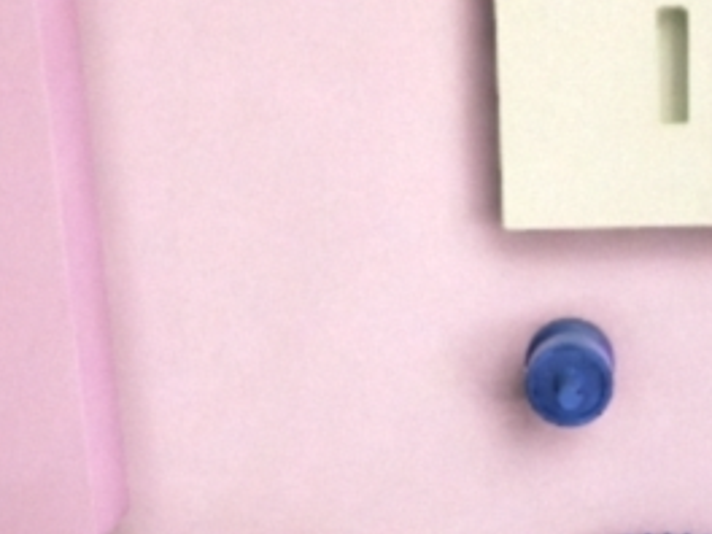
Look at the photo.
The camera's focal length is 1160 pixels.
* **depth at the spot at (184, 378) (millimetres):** 196
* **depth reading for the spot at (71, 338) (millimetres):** 184
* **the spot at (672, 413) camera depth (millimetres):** 183
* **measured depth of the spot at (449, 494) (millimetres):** 192
